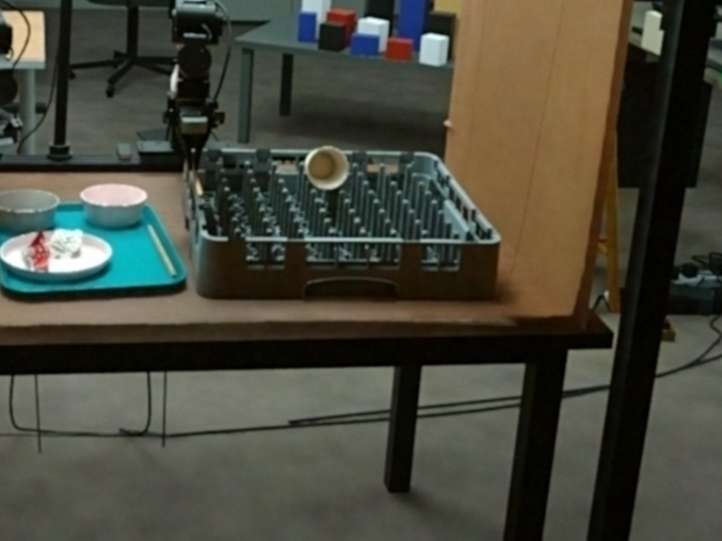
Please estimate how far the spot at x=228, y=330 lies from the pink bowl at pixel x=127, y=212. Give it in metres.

0.45 metres

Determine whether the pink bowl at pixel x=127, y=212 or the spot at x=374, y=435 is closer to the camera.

the pink bowl at pixel x=127, y=212

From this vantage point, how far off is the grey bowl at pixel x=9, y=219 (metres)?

2.27 metres

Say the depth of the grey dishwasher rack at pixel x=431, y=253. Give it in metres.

2.29 metres

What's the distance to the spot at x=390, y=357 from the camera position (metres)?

2.10 metres

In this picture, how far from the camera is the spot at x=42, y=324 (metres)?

1.97 metres

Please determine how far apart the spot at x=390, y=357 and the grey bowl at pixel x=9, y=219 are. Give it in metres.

0.72 metres

